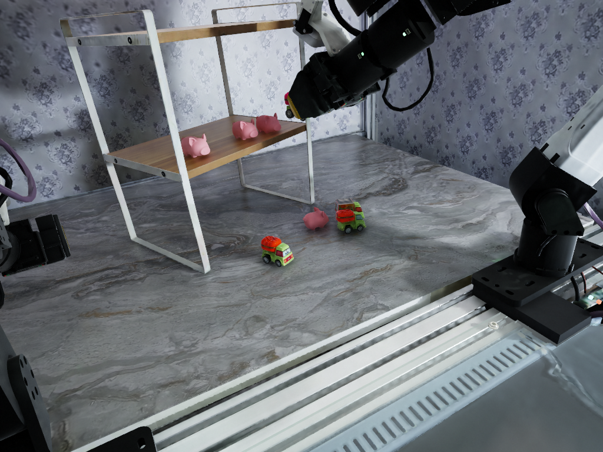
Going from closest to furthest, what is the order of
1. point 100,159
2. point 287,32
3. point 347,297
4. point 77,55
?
point 347,297 → point 77,55 → point 100,159 → point 287,32

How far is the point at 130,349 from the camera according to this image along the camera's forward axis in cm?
49.2

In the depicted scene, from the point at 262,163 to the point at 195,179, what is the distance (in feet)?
0.59

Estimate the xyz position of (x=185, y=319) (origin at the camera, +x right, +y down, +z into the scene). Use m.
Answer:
(-0.151, 0.123, 0.534)

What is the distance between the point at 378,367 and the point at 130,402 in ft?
0.87

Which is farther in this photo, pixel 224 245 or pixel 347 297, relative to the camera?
pixel 224 245

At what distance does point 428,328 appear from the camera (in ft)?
1.62

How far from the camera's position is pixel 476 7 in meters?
0.40

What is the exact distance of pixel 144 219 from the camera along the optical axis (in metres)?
0.81

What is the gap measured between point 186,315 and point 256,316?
94mm

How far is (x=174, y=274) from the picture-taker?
631mm

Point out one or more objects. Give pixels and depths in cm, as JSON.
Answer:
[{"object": "pink plastic toy", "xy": [244, 130], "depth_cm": 67.1}]

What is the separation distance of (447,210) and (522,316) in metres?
0.31

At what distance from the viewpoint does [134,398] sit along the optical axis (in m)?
0.43

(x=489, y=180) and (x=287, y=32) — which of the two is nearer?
(x=489, y=180)

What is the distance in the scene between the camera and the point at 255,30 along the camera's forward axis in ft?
1.97

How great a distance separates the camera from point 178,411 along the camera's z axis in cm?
42.2

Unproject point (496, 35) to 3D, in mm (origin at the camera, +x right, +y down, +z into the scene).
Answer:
(407, -398, 855)
